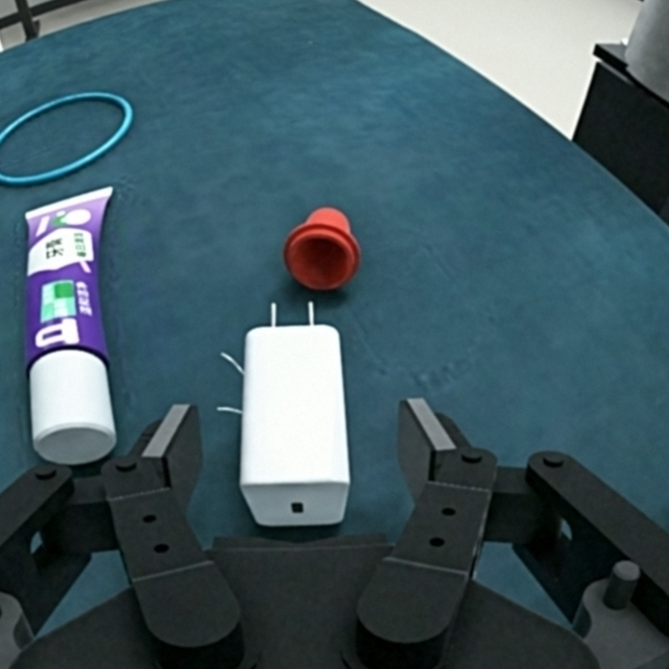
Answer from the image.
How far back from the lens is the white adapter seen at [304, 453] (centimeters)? around 13.1 cm
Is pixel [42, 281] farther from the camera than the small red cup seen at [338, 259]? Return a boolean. false
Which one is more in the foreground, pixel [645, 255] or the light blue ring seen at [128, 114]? pixel [645, 255]
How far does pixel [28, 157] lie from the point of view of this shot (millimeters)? around 293 mm
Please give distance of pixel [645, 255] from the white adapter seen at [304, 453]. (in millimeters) around 233 mm
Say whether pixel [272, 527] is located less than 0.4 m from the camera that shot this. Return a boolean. true
